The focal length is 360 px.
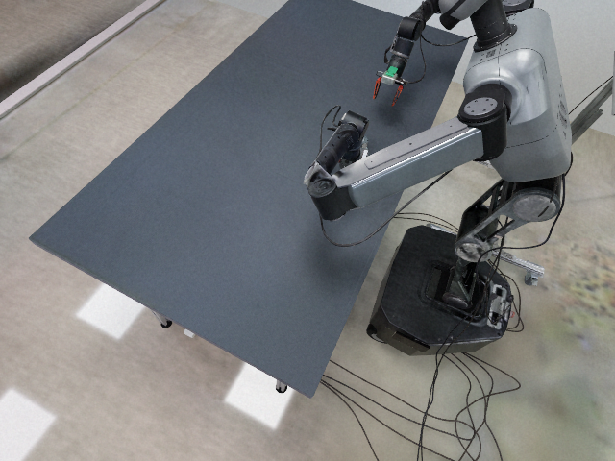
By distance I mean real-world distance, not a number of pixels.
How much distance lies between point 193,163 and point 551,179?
107.2cm

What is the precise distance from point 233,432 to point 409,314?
92.5cm

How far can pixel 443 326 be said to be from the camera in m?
1.585

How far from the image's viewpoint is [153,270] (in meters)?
0.994

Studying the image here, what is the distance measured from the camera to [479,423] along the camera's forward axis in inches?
66.35

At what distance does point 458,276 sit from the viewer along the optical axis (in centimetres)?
150.3

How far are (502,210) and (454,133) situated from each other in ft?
1.677

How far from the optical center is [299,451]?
1.564m

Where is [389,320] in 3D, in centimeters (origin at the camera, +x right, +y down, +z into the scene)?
(35.7, 39.0, 158.5)

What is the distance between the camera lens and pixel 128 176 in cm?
115.7

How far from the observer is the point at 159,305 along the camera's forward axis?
37.12 inches

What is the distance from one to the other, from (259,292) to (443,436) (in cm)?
124.9

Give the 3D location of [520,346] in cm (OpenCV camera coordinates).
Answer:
(110.8, 60.3, 189.9)

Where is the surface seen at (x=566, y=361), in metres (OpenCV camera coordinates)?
(1.332, 0.675, 1.876)

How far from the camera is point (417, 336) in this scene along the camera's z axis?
5.099 ft

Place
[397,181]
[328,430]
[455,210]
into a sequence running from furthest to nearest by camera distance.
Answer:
1. [455,210]
2. [328,430]
3. [397,181]

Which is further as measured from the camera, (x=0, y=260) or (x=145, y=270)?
(x=0, y=260)

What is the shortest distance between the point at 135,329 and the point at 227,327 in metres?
1.086

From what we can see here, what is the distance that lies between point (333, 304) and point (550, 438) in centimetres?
146.2

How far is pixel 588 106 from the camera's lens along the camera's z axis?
161.7 centimetres

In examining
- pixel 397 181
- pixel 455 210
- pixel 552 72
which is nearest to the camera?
pixel 397 181

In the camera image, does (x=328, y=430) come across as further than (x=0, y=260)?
No

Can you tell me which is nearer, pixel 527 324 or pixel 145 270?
pixel 145 270
